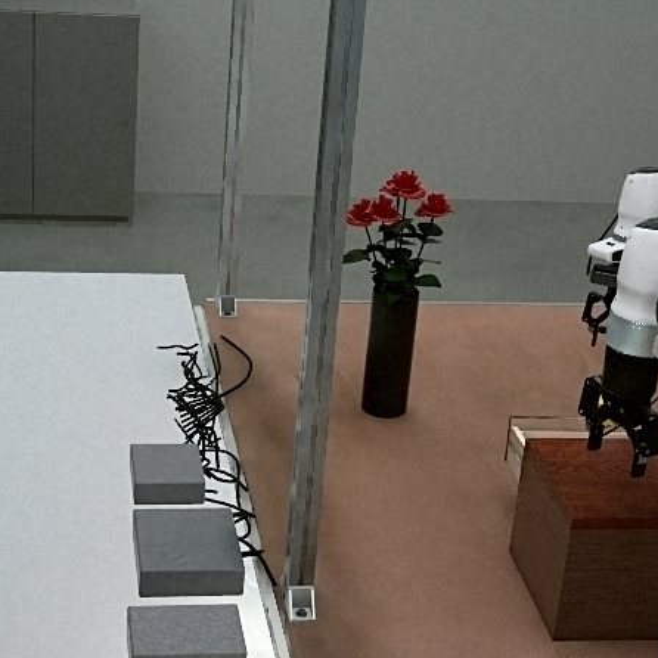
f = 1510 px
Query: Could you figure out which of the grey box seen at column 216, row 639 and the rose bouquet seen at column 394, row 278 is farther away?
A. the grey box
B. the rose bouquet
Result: B. the rose bouquet
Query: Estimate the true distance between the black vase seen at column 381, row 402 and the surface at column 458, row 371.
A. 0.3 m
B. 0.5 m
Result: A. 0.3 m
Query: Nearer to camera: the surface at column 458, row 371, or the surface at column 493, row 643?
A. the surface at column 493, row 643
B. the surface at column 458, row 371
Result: A. the surface at column 493, row 643
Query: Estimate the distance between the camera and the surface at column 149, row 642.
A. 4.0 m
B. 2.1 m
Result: B. 2.1 m
